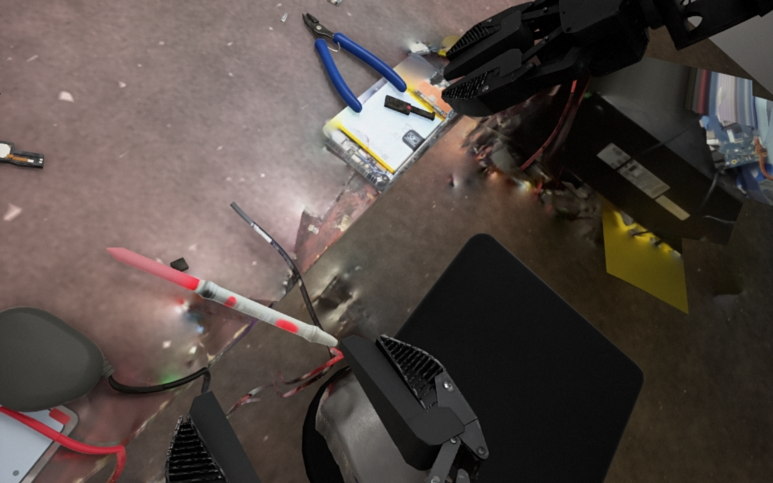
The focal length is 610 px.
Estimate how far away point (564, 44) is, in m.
0.49
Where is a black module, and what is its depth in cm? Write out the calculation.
Position in the image: (394, 105)
Edge pixels: (384, 100), (434, 118)
Size in the image = √((434 − 384)² + (118 − 100)²) = 53 px
Real size ≈ 5.2 cm
Distance = focal length × real size / size in the image = 610 × 5.2 / 53 = 59.8 cm
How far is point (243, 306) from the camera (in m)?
0.43
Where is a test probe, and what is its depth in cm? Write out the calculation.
Position in the image: (139, 262)
Edge pixels: (106, 248), (337, 343)
Size in the image = √((337 − 106)² + (343 − 248)²) = 250 px
Real size ≈ 17.4 cm
Distance = focal length × real size / size in the image = 610 × 17.4 / 250 = 42.5 cm
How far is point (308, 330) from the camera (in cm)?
45.1
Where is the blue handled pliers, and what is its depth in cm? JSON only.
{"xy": [397, 81], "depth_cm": 58.2}
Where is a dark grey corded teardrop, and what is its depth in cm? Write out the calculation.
Position in the image: (52, 369)
Edge pixels: (57, 316), (57, 406)
Size in the image = 406 − 316 = 90 px
Real size ≈ 5.4 cm
Distance = focal length × real size / size in the image = 610 × 5.4 / 90 = 36.6 cm
